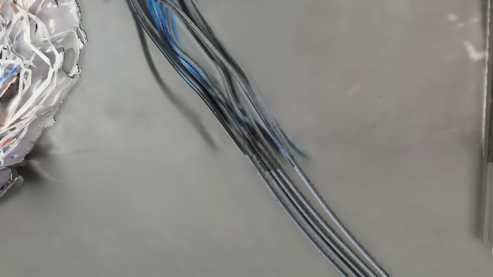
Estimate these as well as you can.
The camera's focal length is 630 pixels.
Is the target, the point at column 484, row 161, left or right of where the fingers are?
right
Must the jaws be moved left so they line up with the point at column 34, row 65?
yes
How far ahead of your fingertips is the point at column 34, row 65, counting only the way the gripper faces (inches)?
10.1
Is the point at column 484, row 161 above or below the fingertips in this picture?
below
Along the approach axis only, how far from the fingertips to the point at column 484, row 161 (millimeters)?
239
